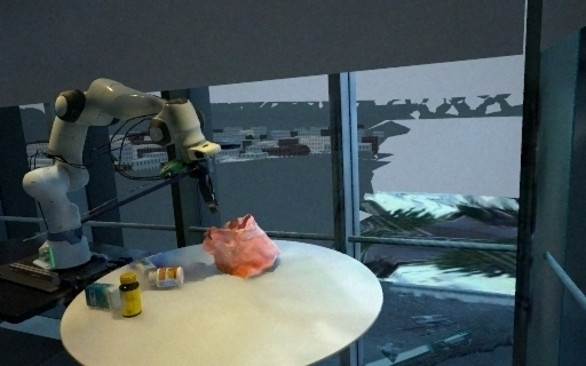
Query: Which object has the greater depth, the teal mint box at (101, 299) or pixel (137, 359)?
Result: The teal mint box at (101, 299).
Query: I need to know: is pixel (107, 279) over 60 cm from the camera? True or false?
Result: True.
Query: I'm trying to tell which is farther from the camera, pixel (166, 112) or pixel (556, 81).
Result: Pixel (556, 81).
